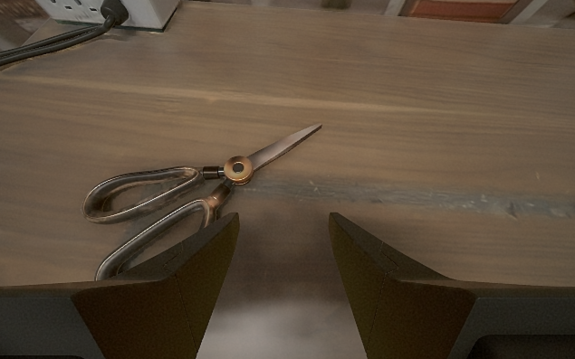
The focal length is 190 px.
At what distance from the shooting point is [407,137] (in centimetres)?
18.4

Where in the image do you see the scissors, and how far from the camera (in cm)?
[231,172], 15.3 cm

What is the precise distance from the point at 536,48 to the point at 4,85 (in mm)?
623

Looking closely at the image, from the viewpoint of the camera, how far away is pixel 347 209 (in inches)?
6.09

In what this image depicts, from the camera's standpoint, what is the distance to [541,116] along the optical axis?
0.200 m

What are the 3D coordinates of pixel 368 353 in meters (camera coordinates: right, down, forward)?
(0.028, 0.059, 0.064)

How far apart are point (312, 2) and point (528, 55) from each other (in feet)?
0.931

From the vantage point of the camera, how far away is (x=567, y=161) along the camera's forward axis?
17.8 centimetres

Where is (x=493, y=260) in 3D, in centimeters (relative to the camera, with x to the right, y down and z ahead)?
(15.5, 6.1, 14.2)

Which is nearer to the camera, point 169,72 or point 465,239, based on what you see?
point 465,239

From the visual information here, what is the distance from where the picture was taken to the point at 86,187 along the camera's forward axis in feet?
0.515

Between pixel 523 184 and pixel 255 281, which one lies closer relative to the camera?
pixel 255 281

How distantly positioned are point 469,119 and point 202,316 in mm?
276

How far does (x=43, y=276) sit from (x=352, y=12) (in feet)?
1.395

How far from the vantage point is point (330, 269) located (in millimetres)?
137

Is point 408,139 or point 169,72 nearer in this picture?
point 408,139

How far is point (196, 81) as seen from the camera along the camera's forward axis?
0.681ft

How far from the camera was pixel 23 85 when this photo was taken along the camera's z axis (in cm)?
19.9
